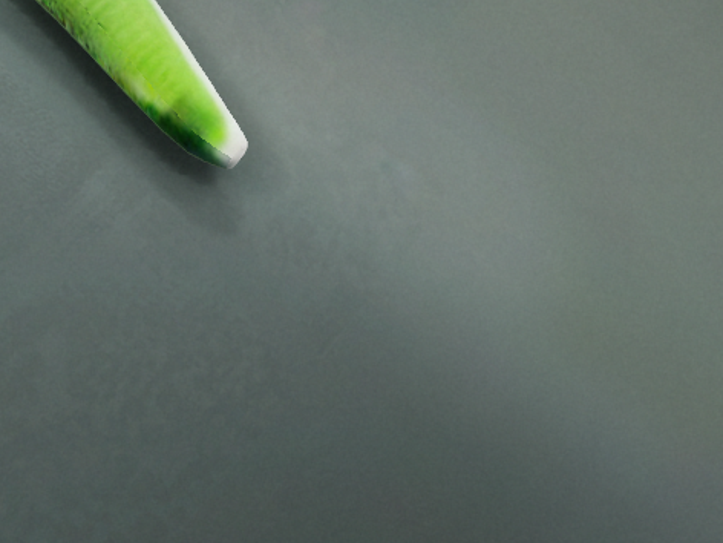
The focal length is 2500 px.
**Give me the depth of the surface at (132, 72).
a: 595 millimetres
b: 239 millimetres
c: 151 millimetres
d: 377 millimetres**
d

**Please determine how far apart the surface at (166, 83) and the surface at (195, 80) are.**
4 millimetres

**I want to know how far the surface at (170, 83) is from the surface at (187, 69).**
4 millimetres

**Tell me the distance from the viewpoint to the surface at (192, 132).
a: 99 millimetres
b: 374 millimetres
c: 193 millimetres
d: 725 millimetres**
b

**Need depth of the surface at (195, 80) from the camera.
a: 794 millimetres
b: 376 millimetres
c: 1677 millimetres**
b

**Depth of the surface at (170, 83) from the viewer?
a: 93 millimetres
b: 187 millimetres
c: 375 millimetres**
c

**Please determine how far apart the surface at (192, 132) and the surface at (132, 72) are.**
13 millimetres

